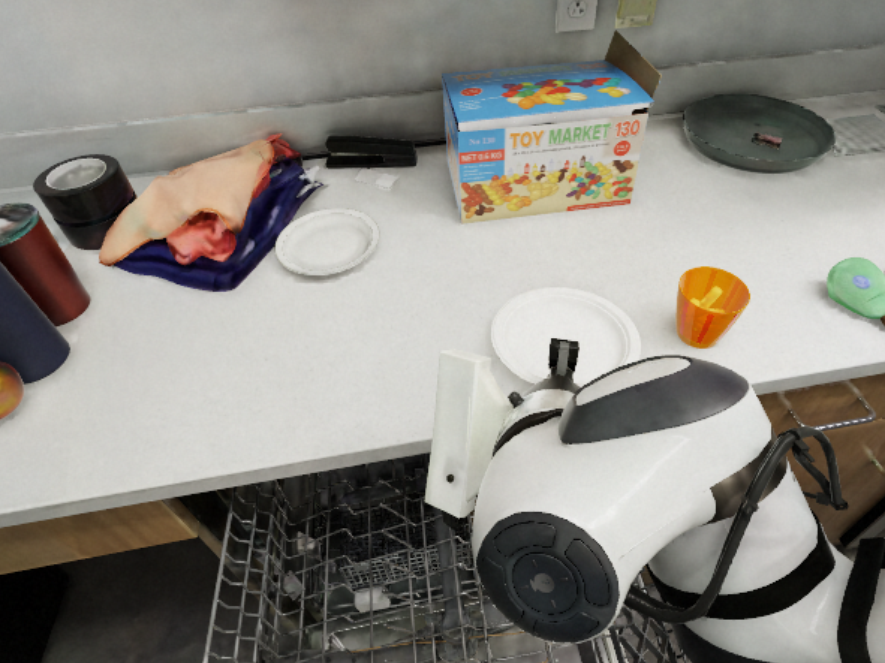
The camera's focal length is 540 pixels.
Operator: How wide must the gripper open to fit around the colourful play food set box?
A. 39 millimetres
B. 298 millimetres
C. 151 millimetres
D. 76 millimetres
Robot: B
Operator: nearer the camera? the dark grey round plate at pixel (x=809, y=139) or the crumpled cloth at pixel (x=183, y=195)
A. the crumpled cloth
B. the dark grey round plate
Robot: A
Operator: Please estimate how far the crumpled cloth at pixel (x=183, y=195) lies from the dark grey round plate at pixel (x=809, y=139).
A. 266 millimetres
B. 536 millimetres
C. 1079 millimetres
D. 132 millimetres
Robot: C
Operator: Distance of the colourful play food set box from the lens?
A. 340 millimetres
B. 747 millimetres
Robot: B
